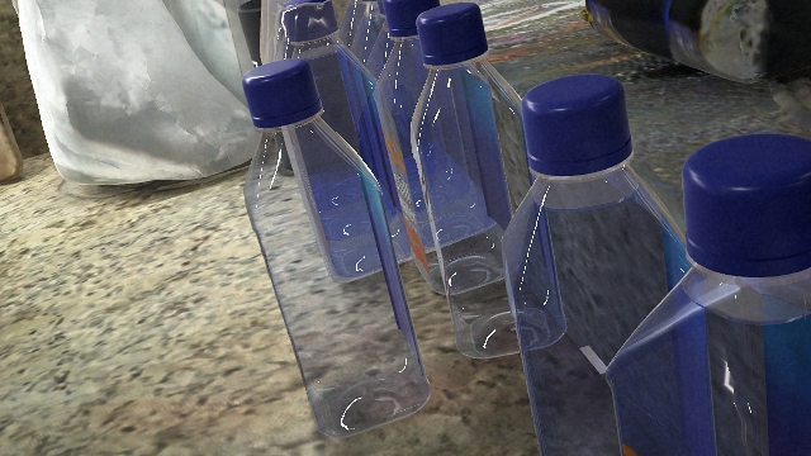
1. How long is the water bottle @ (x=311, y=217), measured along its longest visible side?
179 mm
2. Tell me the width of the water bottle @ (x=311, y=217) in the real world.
57 mm
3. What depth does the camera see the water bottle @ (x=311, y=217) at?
370 mm
